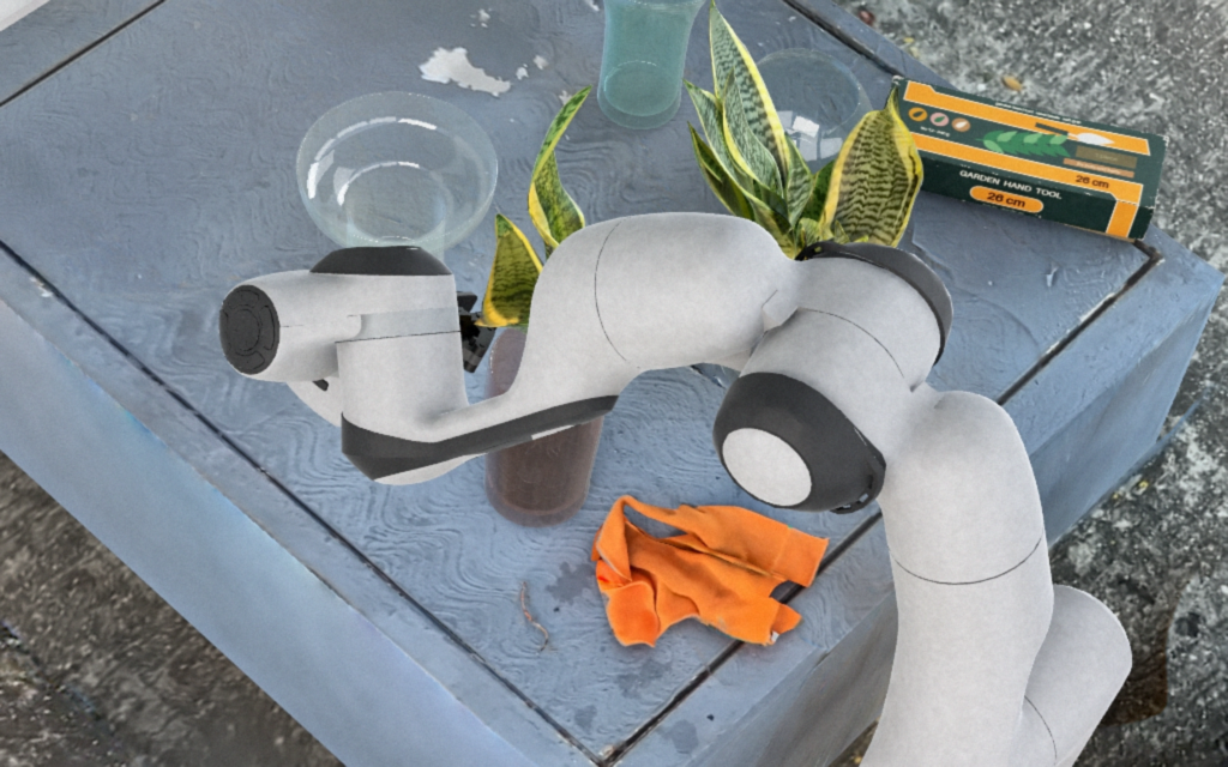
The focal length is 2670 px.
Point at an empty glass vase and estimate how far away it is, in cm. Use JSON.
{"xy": [384, 164], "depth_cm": 255.9}
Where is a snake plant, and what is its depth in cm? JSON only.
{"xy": [813, 204], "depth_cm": 251.7}
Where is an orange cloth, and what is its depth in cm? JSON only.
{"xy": [642, 580], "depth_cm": 241.8}
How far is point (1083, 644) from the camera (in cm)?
197.7
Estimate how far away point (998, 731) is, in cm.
189.9
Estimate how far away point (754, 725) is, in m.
2.38
